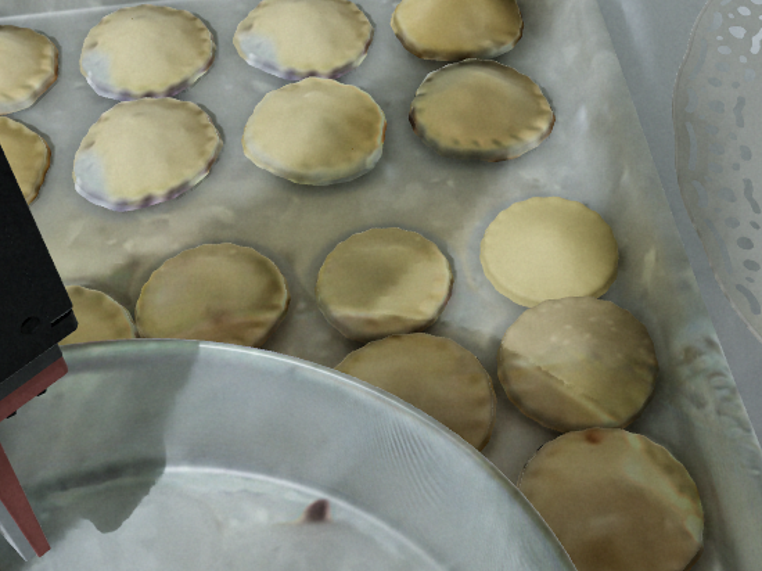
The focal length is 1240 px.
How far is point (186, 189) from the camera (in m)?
0.46
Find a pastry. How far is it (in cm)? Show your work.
Pixel: (477, 128)
Edges: (410, 104), (554, 115)
Size in the image = sqrt((554 - 410)**2 + (115 - 104)**2) = 144 px
Real size ~ 5.7 cm
Depth = focal length * real size / size in the image = 1240 * 5.7 / 144 = 49.1 cm
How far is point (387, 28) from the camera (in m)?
0.52
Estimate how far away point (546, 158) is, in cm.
47.7
